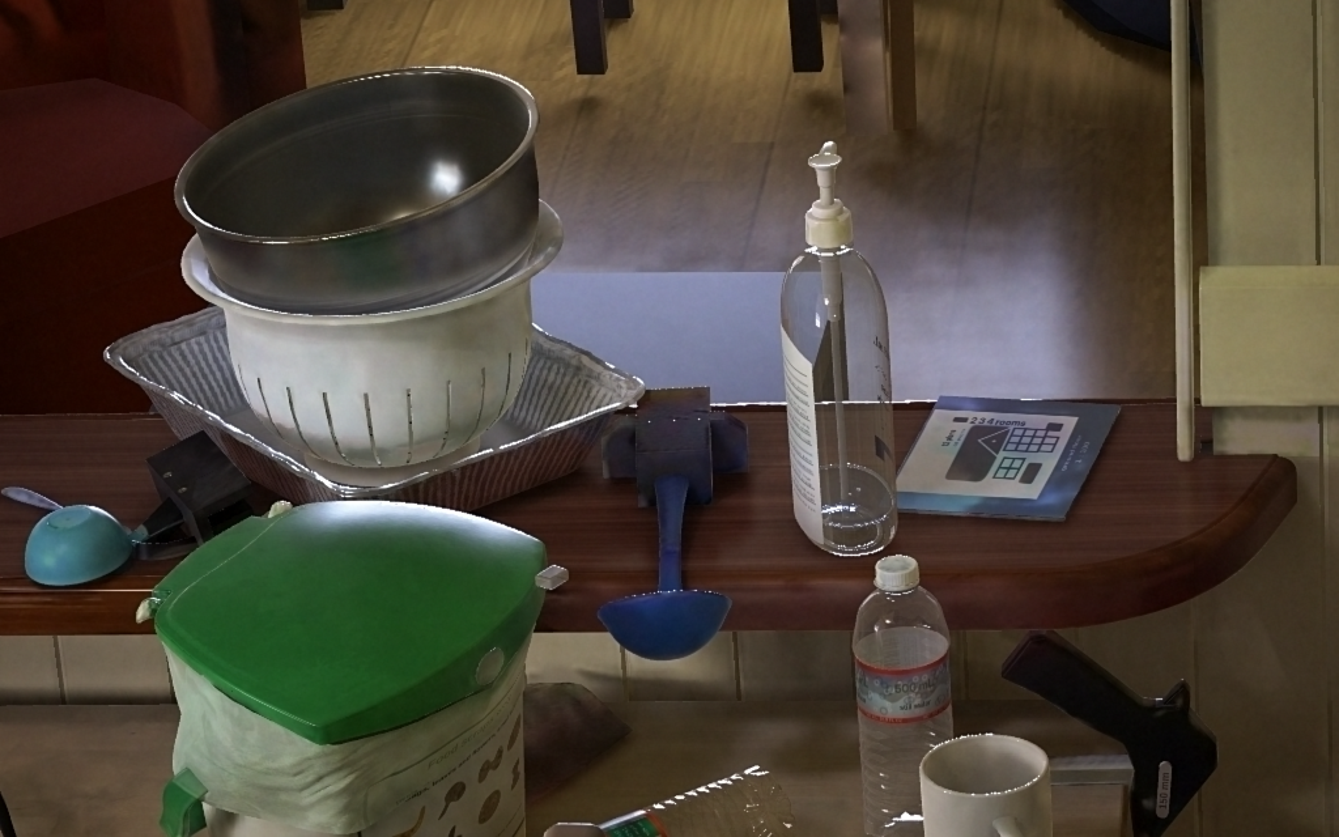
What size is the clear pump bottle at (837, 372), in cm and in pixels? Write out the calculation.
Real size ≈ 20.8 cm
Opposite edges: (830, 248), (848, 555)
Size in pixels = √((848 - 830)² + (555 - 248)²) = 308 px
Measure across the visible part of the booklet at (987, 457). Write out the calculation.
Real size ≈ 13.0 cm
Opposite edges: (909, 453), (1093, 463)
Size in pixels = √((1093 - 909)² + (463 - 453)²) = 184 px
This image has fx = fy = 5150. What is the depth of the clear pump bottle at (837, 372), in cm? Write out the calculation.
Distance = focal length × real size / size in pixels = 5150 × 20.8 / 308 = 347.8 cm
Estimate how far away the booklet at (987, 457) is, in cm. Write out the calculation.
Distance = focal length × real size / size in pixels = 5150 × 13.0 / 184 = 363.9 cm
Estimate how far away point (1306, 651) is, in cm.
360.2
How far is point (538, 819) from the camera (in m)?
3.468
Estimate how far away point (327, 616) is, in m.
3.243
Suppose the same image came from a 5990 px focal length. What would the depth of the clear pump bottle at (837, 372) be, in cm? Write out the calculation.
Distance = focal length × real size / size in pixels = 5990 × 20.8 / 308 = 404.5 cm
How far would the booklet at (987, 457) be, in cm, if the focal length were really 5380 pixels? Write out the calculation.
Distance = focal length × real size / size in pixels = 5380 × 13.0 / 184 = 380.1 cm
